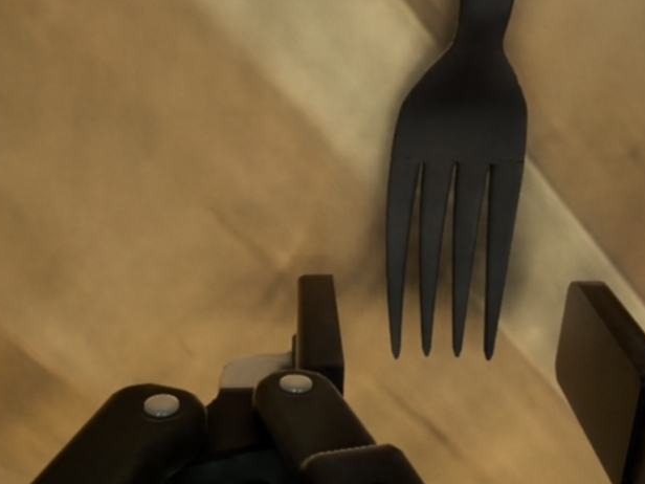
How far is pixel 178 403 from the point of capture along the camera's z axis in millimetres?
115

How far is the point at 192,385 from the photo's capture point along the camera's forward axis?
189 millimetres

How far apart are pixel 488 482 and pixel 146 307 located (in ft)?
0.30

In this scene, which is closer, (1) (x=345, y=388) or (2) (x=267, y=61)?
(2) (x=267, y=61)

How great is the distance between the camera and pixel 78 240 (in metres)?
0.17

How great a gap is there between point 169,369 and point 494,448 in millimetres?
78

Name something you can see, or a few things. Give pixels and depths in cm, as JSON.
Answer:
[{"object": "black utensil", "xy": [464, 114], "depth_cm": 15.8}]

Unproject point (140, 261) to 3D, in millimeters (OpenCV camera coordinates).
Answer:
(-36, 4, 173)

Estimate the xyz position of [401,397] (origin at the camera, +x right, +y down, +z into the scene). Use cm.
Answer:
(1.8, 3.5, 19.3)

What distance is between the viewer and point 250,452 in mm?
116

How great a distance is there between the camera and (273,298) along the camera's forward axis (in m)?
0.18

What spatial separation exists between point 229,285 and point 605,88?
0.08 meters

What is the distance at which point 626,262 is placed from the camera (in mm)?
177

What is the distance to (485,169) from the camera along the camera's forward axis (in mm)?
163

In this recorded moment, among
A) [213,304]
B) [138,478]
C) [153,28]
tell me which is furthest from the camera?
[213,304]

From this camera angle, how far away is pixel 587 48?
0.15 m

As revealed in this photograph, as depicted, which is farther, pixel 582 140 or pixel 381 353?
pixel 381 353

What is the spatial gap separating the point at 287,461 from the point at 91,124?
8.0cm
